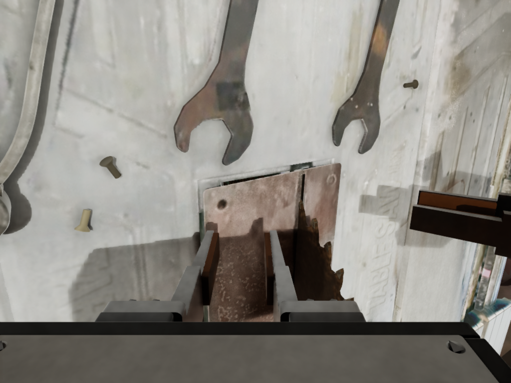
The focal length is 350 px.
> you're the gripper. is the dark screw seen at (115,171) less than 20 centimeters from your fingertips?
yes
> What's the vertical misalignment between the gripper heading and the dark circular saw blade seen at (317,263), seen in the wrist cam? Measure in cm. Round it. Just the number. Count up as positive.
-4
> How far are the gripper fingertips from the spot at pixel (333,280)? Measure in cm. Round it. Just the number.
9
> Are you pointing at the open end wrench seen at (228,99) closely enough that the miss is under 5 centimeters?
no
> Tell me whether the dark circular saw blade seen at (317,263) is left or right of the end effector.
right
> How far must the end effector travel sideways and vertically to aim directly at the spot at pixel (214,118)? Measure in cm. Round it. Just the number. Positive means right and up.
(-2, 7)
> What is the remaining forward travel for the fingers to reach the spot at pixel (214,118)? Measure in cm. Round it. Just the number.
4
> how far ahead along the gripper direction is the dark circular saw blade seen at (317,263)
Measure in cm. Round it. Just the number.
5
